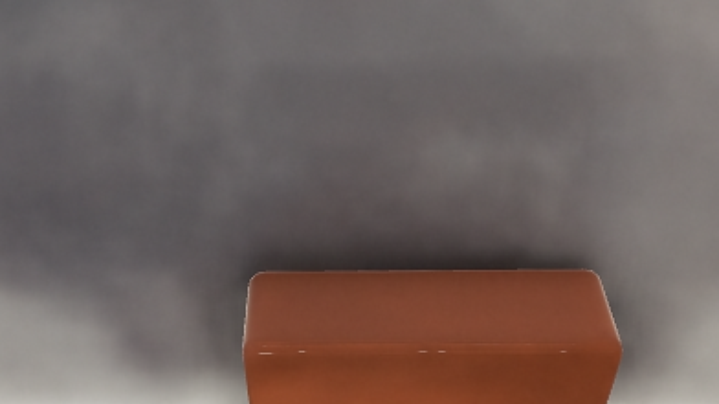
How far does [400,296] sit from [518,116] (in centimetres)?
2.4

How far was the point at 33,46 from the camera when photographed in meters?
0.09

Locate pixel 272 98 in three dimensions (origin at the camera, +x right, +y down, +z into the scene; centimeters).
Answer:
(-0.9, -1.0, 9.4)

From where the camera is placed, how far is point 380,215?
0.340ft

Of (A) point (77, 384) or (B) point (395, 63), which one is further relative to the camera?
(A) point (77, 384)

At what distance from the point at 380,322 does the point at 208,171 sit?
2.4cm

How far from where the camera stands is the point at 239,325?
114mm

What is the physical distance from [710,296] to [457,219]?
0.108ft

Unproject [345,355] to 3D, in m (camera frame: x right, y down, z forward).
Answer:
(-0.001, 0.016, 0.098)

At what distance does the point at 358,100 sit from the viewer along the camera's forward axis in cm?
9.4

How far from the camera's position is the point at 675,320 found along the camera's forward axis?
114mm

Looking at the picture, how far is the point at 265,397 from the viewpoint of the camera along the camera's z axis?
0.10m

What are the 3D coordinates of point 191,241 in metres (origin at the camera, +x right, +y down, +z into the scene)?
(-0.019, 0.004, 0.106)

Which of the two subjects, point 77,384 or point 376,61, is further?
point 77,384

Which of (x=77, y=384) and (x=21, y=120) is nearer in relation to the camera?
(x=21, y=120)

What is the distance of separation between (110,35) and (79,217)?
2.3 cm

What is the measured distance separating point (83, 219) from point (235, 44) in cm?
2.8

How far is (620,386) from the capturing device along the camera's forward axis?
0.398ft

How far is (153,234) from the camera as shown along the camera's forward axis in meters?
0.10

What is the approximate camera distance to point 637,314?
11.3 centimetres
